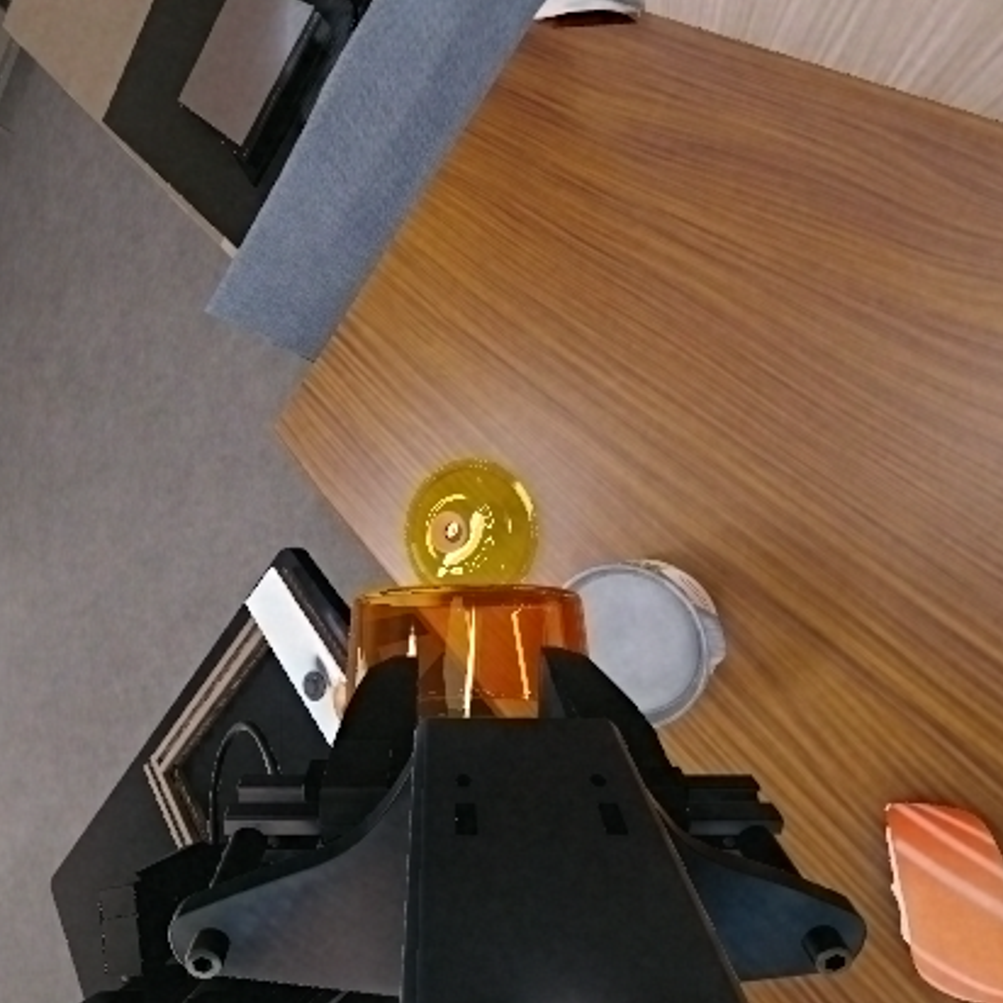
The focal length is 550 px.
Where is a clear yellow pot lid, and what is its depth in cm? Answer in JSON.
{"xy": [497, 529], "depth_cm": 29.9}
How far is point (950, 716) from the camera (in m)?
0.209
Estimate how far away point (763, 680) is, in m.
0.242
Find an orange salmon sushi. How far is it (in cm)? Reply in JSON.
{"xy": [940, 901], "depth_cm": 18.9}
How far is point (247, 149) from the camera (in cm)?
42.6
